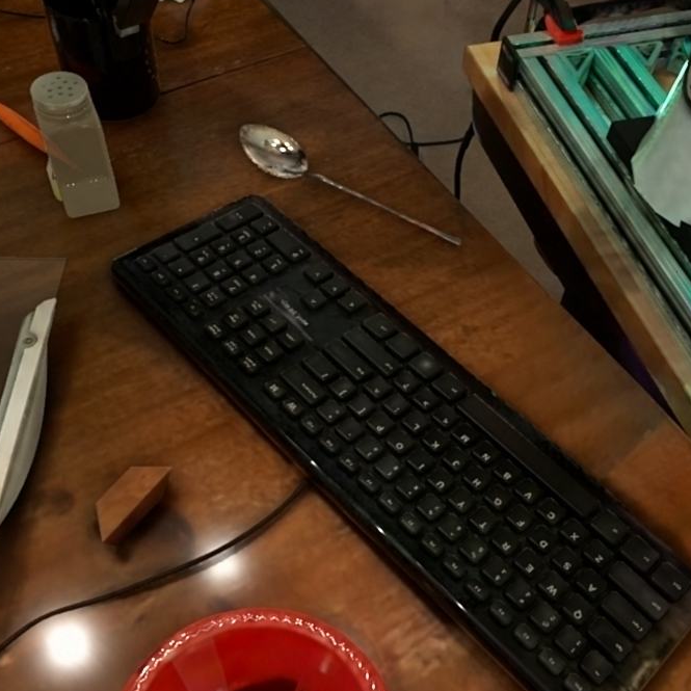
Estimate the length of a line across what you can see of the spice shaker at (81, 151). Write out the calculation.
Actual size ≈ 4.2 cm
Endpoints: (48, 159), (105, 146)
Apparent size = √((105 − 48)² + (159 − 146)²) = 58 px
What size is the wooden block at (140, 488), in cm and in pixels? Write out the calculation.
Actual size ≈ 5.4 cm
Endpoints: (99, 529), (163, 466)
Apparent size = √((163 − 99)² + (529 − 466)²) = 90 px
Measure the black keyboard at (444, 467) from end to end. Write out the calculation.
Actual size ≈ 45.0 cm
Endpoints: (193, 221), (654, 674)
Apparent size = √((654 − 193)² + (674 − 221)²) = 646 px
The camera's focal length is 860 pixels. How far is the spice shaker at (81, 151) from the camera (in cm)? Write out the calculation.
Depth = focal length × actual size ÷ apparent size = 860 × 4.2 ÷ 58 = 62.3 cm
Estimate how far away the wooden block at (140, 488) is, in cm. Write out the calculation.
Depth = focal length × actual size ÷ apparent size = 860 × 5.4 ÷ 90 = 51.6 cm
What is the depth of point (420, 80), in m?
2.097
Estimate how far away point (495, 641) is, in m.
0.495
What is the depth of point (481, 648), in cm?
51.3
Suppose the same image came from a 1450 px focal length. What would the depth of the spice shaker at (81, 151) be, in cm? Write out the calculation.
Depth = focal length × actual size ÷ apparent size = 1450 × 4.2 ÷ 58 = 105.0 cm
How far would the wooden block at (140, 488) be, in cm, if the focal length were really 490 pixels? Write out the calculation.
Depth = focal length × actual size ÷ apparent size = 490 × 5.4 ÷ 90 = 29.4 cm
